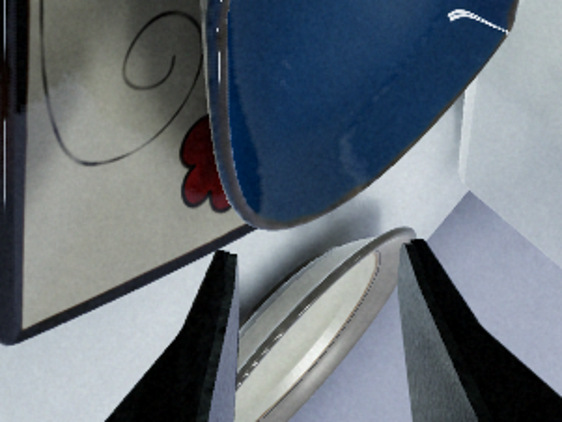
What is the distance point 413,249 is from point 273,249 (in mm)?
193

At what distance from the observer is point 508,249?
2.009 feet

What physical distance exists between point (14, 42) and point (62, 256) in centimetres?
6.8

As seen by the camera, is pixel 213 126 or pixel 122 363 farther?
pixel 122 363

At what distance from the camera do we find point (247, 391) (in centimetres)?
41.7

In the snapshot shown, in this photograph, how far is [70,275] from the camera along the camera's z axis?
0.16 metres

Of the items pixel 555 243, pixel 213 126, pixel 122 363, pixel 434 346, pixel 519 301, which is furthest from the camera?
pixel 519 301

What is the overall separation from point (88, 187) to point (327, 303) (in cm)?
30.7

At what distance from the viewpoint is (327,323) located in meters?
0.47

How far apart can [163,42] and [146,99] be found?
0.050ft

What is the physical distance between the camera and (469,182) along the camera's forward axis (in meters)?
0.48

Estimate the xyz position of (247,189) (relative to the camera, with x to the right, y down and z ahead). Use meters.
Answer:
(-0.009, -0.005, 0.161)

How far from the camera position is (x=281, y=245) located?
310mm

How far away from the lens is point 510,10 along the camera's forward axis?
22.8 centimetres

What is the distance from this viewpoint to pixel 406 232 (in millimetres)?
363

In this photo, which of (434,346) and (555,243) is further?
(555,243)

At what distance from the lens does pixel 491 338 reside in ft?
0.30

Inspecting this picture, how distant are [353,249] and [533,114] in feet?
0.38

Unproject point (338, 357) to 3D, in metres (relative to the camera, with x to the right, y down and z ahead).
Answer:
(0.047, 0.121, 0.491)

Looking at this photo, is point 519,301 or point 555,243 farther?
point 519,301

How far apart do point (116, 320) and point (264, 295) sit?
0.417ft

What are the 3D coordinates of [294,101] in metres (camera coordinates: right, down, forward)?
(0.004, -0.033, 0.187)

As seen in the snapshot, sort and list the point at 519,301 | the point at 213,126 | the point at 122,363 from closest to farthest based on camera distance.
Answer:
the point at 213,126 < the point at 122,363 < the point at 519,301
